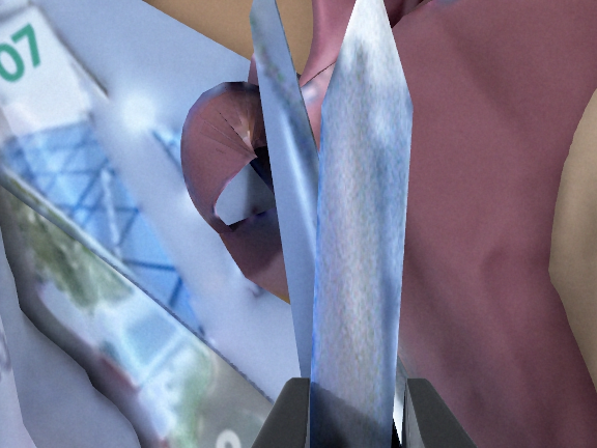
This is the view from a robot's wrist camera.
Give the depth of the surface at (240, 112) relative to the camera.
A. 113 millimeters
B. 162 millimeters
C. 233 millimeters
C
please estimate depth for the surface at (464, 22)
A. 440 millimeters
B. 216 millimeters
B
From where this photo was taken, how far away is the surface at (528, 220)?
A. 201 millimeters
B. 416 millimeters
A
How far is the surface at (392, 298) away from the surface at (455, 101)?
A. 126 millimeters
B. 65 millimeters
A
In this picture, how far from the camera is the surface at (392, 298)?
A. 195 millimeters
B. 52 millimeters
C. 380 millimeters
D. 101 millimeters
D
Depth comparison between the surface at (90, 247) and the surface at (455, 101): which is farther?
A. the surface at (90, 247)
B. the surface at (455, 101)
A
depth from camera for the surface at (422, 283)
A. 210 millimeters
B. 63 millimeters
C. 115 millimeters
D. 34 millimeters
A
